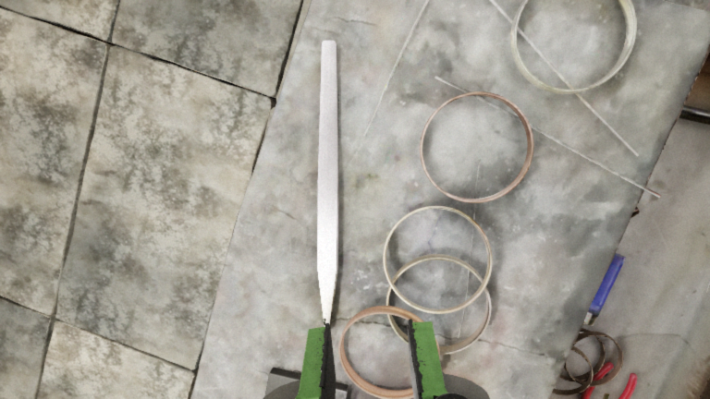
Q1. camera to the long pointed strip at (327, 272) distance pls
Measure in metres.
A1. 0.247 metres

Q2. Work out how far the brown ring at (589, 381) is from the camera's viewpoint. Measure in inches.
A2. 17.1 inches

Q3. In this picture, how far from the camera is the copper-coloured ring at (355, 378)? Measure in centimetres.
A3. 25.9 centimetres

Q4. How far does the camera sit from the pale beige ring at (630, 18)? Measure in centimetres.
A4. 21.1 centimetres

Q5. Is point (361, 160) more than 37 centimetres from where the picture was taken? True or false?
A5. False

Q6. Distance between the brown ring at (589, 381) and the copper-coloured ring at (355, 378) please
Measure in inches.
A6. 12.4 inches

